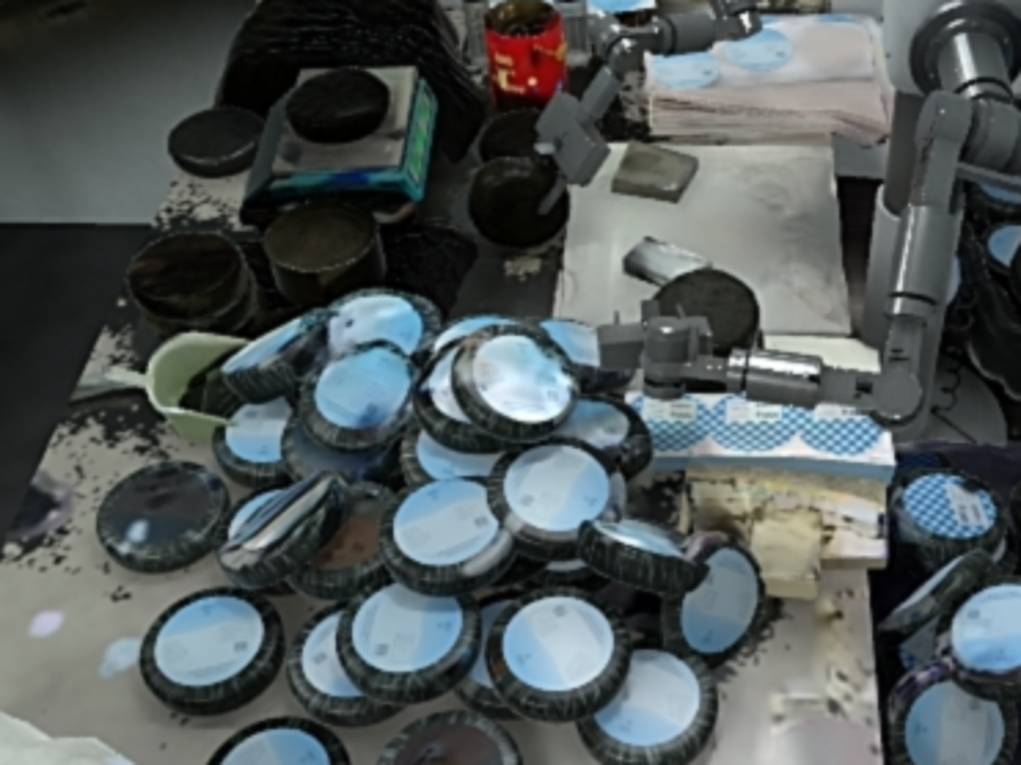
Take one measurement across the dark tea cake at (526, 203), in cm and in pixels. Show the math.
Physical span ≈ 19.0 cm
Edge pixels: (465, 203), (568, 203)
Span in the image = 568 - 465 = 103 px
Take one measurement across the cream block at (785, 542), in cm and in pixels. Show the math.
Physical span ≈ 13.5 cm
Edge pixels: (781, 596), (788, 509)
Span in the image = √((788 - 781)² + (596 - 509)²) = 87 px
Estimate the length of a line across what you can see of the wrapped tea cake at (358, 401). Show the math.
Physical span ≈ 19.2 cm
Edge pixels: (318, 442), (405, 355)
Span in the image = √((405 - 318)² + (442 - 355)²) = 123 px
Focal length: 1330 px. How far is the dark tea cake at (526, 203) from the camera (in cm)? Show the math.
Distance from the camera = focal length · physical span / span in the image = 1330 · 19.0 / 103 = 245.3 cm
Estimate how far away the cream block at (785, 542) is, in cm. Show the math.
Distance from the camera = focal length · physical span / span in the image = 1330 · 13.5 / 87 = 206.4 cm
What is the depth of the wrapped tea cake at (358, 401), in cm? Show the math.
Distance from the camera = focal length · physical span / span in the image = 1330 · 19.2 / 123 = 207.6 cm
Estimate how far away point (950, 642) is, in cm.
194.7
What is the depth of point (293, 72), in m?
2.763
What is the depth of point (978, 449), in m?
2.364
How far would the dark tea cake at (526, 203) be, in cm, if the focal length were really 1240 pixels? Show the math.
Distance from the camera = focal length · physical span / span in the image = 1240 · 19.0 / 103 = 228.7 cm
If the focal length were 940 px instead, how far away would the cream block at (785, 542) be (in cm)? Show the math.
Distance from the camera = focal length · physical span / span in the image = 940 · 13.5 / 87 = 145.9 cm
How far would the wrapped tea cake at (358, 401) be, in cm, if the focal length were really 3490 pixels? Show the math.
Distance from the camera = focal length · physical span / span in the image = 3490 · 19.2 / 123 = 544.8 cm
